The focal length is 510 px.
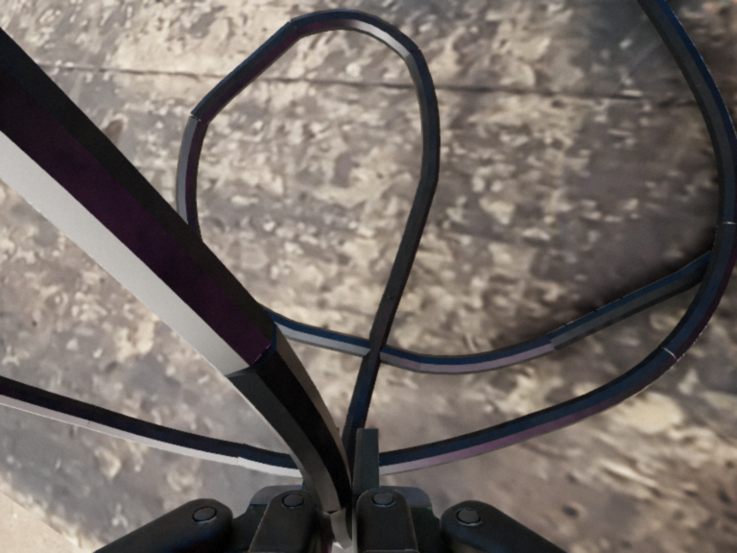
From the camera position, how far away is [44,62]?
40.1 centimetres

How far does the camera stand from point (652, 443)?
0.637 feet

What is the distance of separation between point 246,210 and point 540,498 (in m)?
0.210

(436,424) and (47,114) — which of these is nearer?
(47,114)

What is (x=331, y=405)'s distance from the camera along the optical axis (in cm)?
25.1

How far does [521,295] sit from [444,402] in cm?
5.9

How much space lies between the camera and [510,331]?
8.75 inches

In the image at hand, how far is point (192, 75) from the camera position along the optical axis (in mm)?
331

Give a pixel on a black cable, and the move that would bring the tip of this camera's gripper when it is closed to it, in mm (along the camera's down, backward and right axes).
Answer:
(147, 250), offset (-59, 117, -12)

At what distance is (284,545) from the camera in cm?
9.9

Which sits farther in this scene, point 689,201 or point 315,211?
point 315,211

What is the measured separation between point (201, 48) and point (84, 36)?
0.124 meters

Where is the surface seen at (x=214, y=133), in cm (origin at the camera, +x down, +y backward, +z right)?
(-8.8, -31.4, -9.6)

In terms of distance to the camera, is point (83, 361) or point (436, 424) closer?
point (436, 424)

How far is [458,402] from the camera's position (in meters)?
0.226

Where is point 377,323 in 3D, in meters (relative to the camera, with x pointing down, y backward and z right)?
(0.019, -0.211, 0.004)

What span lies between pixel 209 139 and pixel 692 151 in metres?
0.257

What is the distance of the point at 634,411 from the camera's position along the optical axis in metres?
0.198
